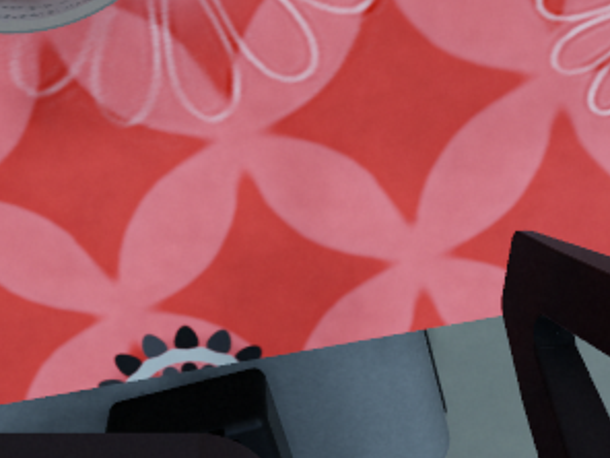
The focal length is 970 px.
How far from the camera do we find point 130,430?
0.899 m

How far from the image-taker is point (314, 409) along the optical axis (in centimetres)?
97.0

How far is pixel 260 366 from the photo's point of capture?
0.944m

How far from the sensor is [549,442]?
0.137m

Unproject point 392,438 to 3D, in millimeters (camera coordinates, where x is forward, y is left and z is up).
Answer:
(991, -85, -209)

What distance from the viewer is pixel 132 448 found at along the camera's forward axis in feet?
0.221

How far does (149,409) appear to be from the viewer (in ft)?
3.022

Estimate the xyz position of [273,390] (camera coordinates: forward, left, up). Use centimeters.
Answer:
(95.7, 3.3, -15.8)

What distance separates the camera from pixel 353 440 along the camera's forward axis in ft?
3.246

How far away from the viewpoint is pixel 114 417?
924 millimetres

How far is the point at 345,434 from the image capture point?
0.985m
